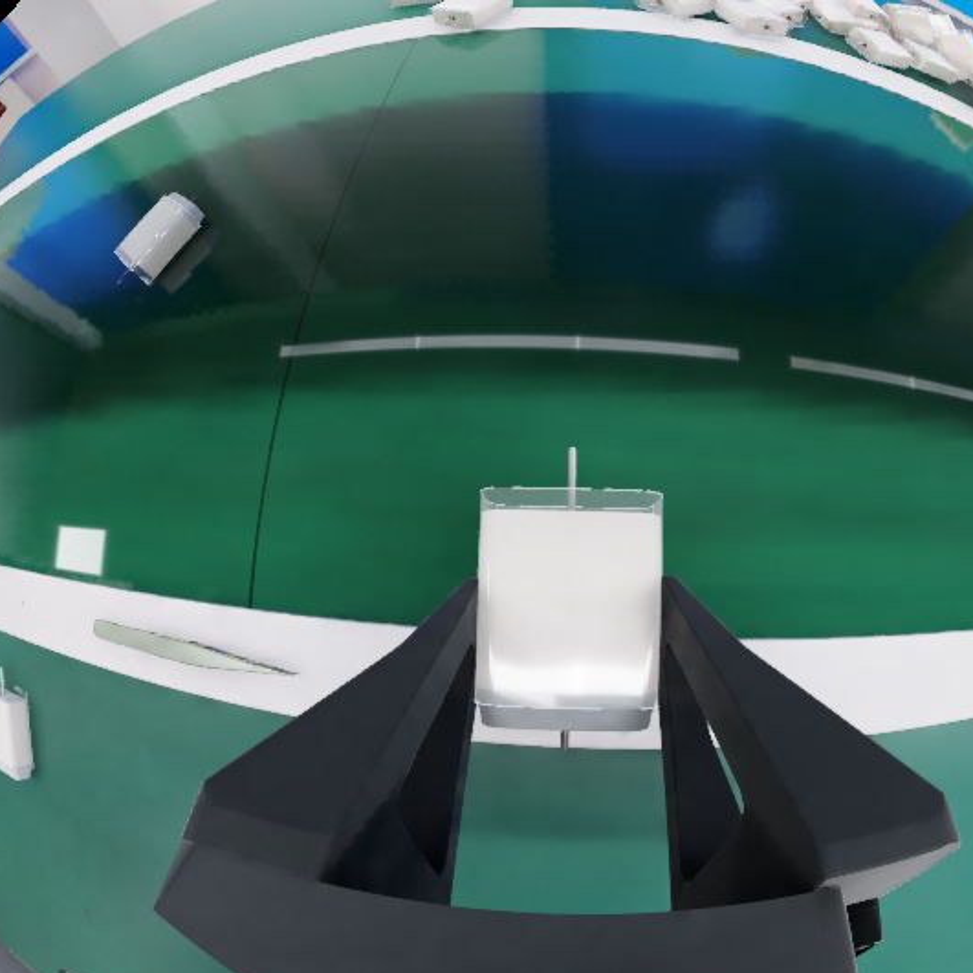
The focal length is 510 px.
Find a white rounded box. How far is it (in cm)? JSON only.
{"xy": [592, 614], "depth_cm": 10.5}
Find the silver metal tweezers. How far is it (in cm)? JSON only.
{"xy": [136, 640], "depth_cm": 17.2}
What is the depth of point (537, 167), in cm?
21.5
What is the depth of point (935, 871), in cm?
15.2
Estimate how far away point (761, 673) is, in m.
0.07
